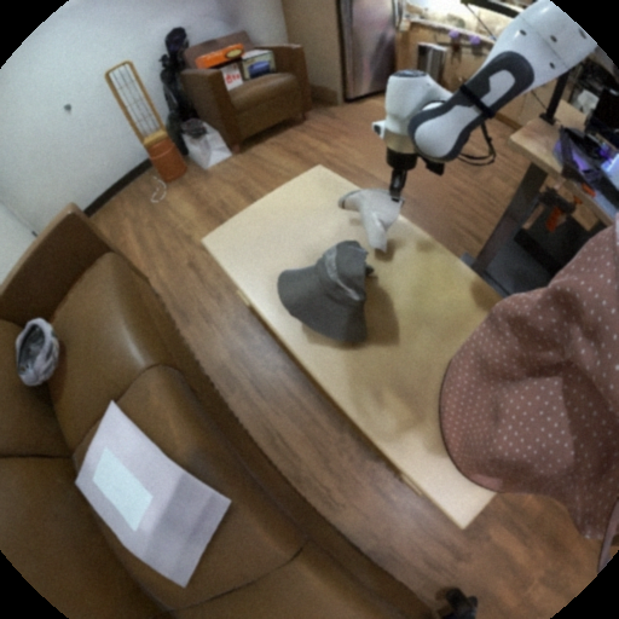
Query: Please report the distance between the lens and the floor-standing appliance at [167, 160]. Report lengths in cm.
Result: The estimated depth of the floor-standing appliance at [167, 160] from the camera is 154.8 centimetres.
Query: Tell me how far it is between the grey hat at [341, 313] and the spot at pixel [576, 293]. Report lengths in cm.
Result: The direct distance between the grey hat at [341, 313] and the spot at pixel [576, 293] works out to 41.8 centimetres.
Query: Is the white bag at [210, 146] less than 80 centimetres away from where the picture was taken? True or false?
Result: False.
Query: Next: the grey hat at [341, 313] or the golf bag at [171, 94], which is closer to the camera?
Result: Comparing the grey hat at [341, 313] and the golf bag at [171, 94], the smaller distance from the camera belongs to the grey hat.
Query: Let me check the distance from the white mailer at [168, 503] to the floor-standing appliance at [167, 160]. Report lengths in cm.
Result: Going straight from the white mailer at [168, 503] to the floor-standing appliance at [167, 160] covers 200.0 centimetres.
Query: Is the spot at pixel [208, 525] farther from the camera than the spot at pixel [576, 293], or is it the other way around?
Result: In this photo, of the spot at pixel [208, 525] and the spot at pixel [576, 293], the more distant one is the spot at pixel [208, 525].
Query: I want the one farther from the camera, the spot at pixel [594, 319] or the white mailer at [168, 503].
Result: In terms of distance to the camera, between the spot at pixel [594, 319] and the white mailer at [168, 503] the larger belongs to the white mailer at [168, 503].
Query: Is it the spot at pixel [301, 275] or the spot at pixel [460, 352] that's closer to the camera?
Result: Weighing the spot at pixel [301, 275] against the spot at pixel [460, 352] for camera distance, the nearer is the spot at pixel [460, 352].
